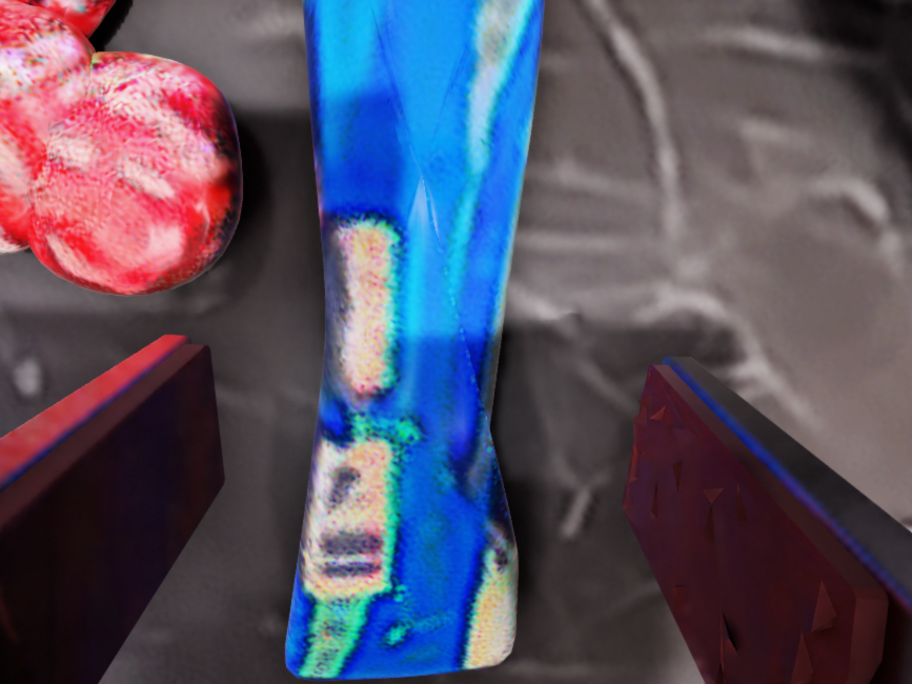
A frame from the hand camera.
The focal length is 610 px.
whats the distance to the blue packet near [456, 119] from the gripper fingers
Give it in inches. Leave out the unit.
1.8
how much do i slide the jaws over and up or down so they're lined up on point [325, 502]
Give it in inches.
0.6 to the left, 0.7 down
what correction lines the end effector up with point [147, 142]? horizontal and vertical
Give it in inches.
1.6 to the left, 1.4 up
find the forward offset of point [147, 142] from the fingertips along the gripper's axis
Give it in inches. Leave out the unit.
0.8
Project the fingertip-to-point [325, 502] vector onto the approach axis: how long is it (inches)? Leave out the unit.
0.4
